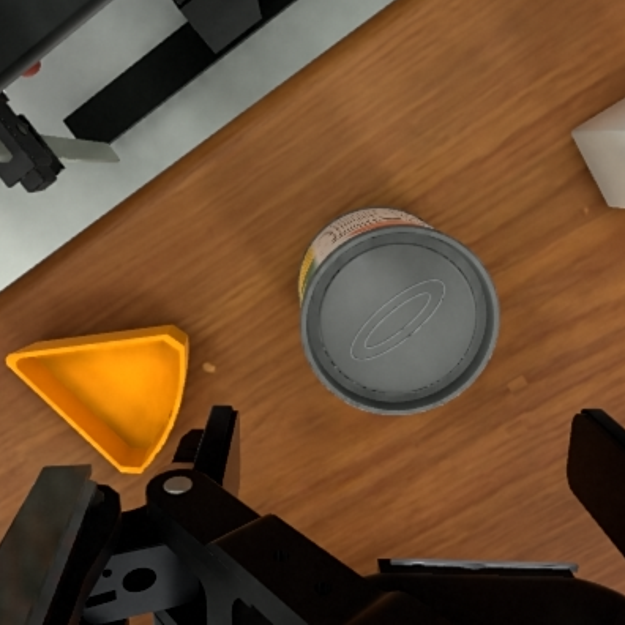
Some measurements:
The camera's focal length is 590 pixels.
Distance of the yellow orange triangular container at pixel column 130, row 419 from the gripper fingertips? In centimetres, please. 13 centimeters
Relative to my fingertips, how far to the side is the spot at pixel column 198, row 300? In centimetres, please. left by 7 centimeters
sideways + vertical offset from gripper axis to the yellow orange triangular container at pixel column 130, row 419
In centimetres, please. left by 10 centimeters and down by 4 centimeters
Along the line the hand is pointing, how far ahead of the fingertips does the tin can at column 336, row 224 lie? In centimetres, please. 7 centimeters
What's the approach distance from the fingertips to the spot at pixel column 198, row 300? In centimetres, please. 8 centimeters
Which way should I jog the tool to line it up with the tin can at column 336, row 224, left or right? left
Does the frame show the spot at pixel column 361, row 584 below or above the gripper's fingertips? below
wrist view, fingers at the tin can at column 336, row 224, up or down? up
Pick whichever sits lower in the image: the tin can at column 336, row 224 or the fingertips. the fingertips
